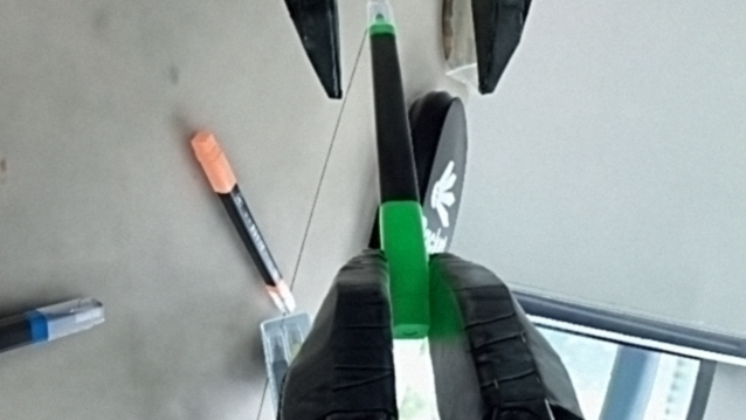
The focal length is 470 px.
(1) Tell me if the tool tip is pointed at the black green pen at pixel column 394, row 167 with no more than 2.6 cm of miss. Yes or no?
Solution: yes
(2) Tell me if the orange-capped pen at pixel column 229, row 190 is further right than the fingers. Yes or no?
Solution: no
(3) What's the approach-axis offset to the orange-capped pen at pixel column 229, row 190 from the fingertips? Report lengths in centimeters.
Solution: about 12.1 cm
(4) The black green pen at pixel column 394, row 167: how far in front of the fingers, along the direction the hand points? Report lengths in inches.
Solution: about 1.0 in
